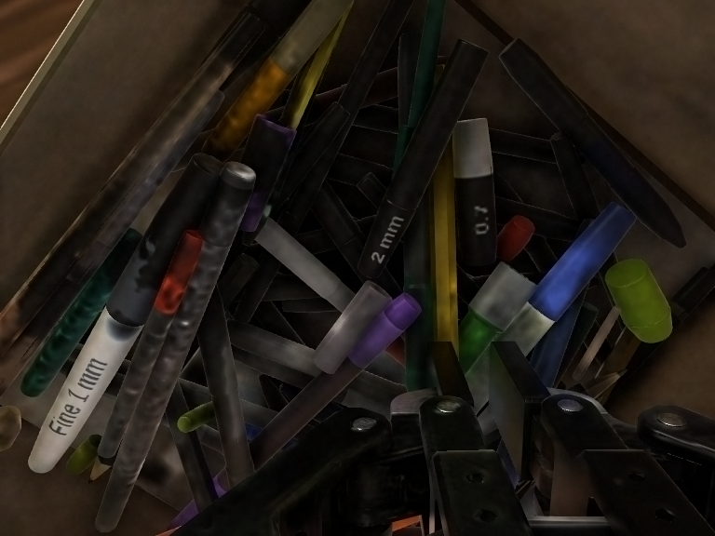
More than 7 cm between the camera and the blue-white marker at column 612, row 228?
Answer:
yes
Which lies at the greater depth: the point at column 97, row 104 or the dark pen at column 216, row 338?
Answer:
the dark pen at column 216, row 338
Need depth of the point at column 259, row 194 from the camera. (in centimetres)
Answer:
14.7 cm
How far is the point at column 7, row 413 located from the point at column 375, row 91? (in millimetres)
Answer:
152 mm
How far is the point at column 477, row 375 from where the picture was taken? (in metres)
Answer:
0.178 m
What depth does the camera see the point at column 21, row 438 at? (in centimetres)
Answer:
21.1 cm
